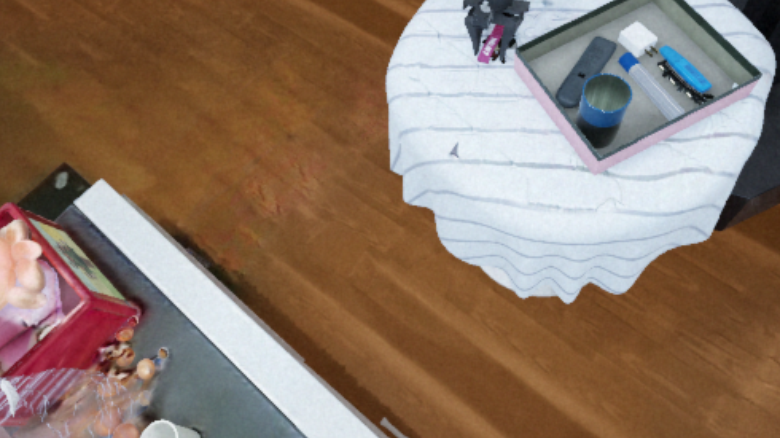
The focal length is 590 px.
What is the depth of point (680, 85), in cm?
94.9
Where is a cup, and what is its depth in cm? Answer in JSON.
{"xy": [604, 128], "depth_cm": 86.4}
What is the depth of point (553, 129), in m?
0.957
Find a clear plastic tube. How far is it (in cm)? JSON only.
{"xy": [640, 74], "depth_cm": 95.4}
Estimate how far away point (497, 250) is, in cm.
105.6
